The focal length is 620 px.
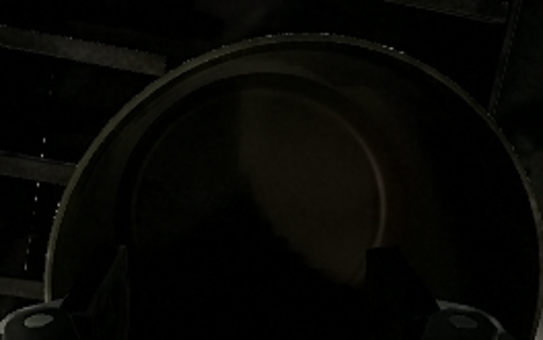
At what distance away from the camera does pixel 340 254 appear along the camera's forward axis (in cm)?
32.7

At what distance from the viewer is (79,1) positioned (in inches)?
13.33

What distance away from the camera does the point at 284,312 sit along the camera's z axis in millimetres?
328

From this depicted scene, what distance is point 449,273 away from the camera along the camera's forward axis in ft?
0.899

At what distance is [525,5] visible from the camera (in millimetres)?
330

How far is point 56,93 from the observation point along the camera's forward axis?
0.344 metres

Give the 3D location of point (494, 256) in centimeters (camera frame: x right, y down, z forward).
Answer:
(8.6, 3.3, 24.3)

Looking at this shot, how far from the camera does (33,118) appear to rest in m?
0.338

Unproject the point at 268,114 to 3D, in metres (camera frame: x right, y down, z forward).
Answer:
(-0.002, -0.028, 0.310)

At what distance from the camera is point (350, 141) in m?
0.319

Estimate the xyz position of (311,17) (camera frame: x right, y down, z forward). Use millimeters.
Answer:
(23, -88, 360)

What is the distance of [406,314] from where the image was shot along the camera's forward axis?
118 mm
